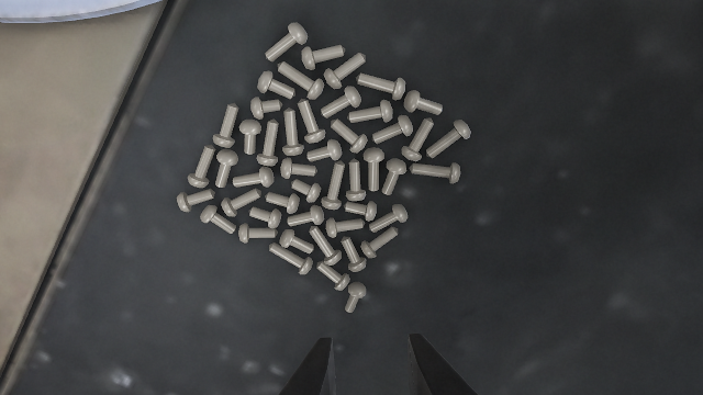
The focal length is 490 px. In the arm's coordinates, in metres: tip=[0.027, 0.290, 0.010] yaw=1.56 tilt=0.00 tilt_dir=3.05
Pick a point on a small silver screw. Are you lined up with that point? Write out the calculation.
Small silver screw: pixel (353, 288)
Where the gripper would land: (368, 312)
Offset right in the picture ~ -0.003 m
Offset up in the picture ~ 0.011 m
Picture right, in the arm's axes = (cos(yaw), sin(yaw)) = (cos(1.56), sin(1.56)) = (0.011, 1.000)
Picture up, in the arm's axes = (-sin(yaw), cos(yaw)) = (-1.000, 0.011)
Move = offset right * picture right + offset up * picture up = -0.003 * (0.011, 1.000) + 0.011 * (-1.000, 0.011) = (-0.011, -0.003) m
Goal = tip + move = (0.027, 0.290) + (-0.011, -0.003) = (0.016, 0.287) m
Length of the move = sqrt((-0.011)**2 + (-0.003)**2) = 0.011 m
Lined up (within 0.02 m)? 0.011 < 0.02, so yes
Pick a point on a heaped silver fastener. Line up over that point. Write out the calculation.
Heaped silver fastener: pixel (341, 286)
Where the gripper would land: (368, 312)
Offset right in the picture ~ -0.006 m
Offset up in the picture ~ 0.012 m
Picture right, in the arm's axes = (cos(yaw), sin(yaw)) = (cos(1.56), sin(1.56)) = (0.011, 1.000)
Picture up, in the arm's axes = (-sin(yaw), cos(yaw)) = (-1.000, 0.011)
Move = offset right * picture right + offset up * picture up = -0.006 * (0.011, 1.000) + 0.012 * (-1.000, 0.011) = (-0.012, -0.006) m
Goal = tip + move = (0.027, 0.290) + (-0.012, -0.006) = (0.015, 0.284) m
Length of the move = sqrt((-0.012)**2 + (-0.006)**2) = 0.013 m
Lined up before the move (within 0.02 m)? 0.013 < 0.02, so yes
